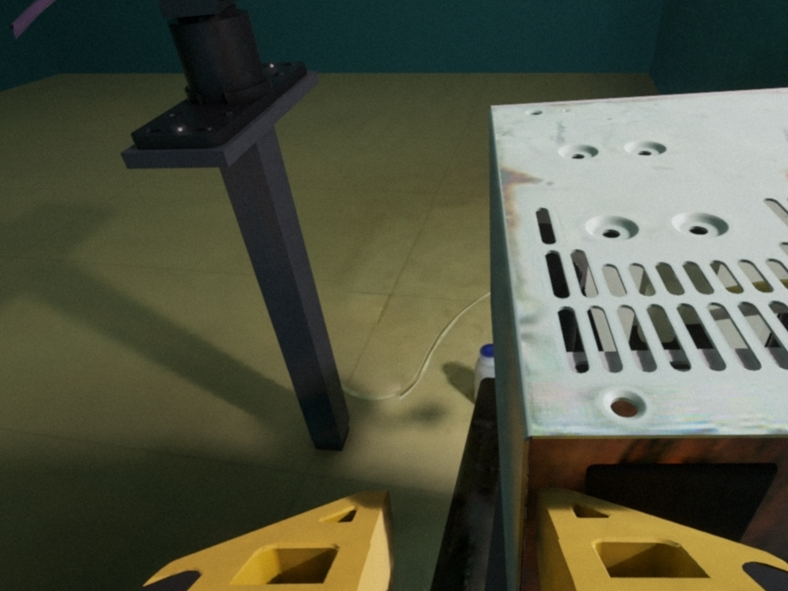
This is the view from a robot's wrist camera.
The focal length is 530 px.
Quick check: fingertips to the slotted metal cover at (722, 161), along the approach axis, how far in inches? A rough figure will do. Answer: 3
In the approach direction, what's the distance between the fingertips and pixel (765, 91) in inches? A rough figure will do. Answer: 5
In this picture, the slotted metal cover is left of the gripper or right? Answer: right
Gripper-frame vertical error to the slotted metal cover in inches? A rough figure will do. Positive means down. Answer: -2
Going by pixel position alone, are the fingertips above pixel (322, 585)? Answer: yes
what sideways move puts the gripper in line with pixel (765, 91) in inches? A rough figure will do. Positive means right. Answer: 4
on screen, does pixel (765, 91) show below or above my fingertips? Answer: above
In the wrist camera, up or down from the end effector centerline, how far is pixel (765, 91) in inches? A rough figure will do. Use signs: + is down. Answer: -3
